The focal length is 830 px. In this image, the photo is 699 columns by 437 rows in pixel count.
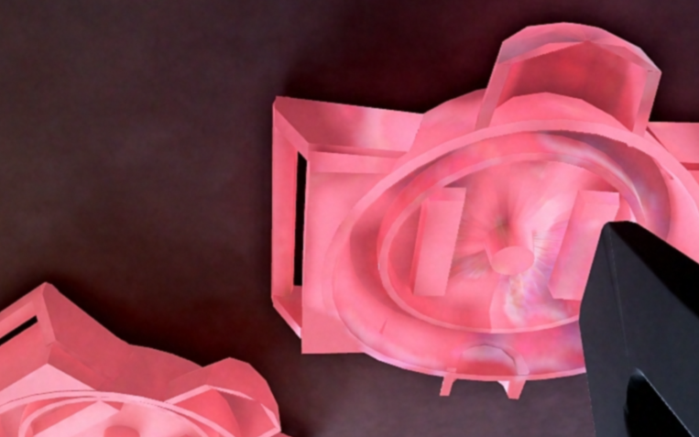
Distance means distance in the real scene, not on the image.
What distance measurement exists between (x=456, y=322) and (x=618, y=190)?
0.03 m

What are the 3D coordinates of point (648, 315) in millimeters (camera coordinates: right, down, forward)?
(25, 8, 71)

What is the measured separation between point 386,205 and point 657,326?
3.9 centimetres

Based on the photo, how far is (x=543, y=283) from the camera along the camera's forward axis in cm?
11.1

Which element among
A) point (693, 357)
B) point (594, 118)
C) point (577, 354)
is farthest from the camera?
point (577, 354)

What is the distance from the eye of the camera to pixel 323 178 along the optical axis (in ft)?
0.29

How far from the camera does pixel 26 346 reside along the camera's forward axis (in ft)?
0.39

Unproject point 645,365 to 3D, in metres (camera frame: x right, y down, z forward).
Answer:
(0.025, 0.012, 0.071)

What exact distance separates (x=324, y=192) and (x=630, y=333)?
0.112 feet

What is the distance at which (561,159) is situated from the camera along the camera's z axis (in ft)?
0.30

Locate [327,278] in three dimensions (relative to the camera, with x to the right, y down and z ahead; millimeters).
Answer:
(-3, 7, 99)

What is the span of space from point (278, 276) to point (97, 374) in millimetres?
31

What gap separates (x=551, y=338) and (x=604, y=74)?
4.4cm

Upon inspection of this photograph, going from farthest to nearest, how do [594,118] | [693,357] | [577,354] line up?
[577,354], [594,118], [693,357]

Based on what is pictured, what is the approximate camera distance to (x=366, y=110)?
94 millimetres

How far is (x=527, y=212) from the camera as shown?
0.334 feet

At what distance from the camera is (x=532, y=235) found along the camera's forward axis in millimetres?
104

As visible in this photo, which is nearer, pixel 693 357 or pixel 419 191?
pixel 693 357

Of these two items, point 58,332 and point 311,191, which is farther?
point 58,332

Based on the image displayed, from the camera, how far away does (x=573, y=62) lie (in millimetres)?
87

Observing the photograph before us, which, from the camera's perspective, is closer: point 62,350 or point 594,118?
point 594,118

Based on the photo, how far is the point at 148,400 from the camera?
0.12 m
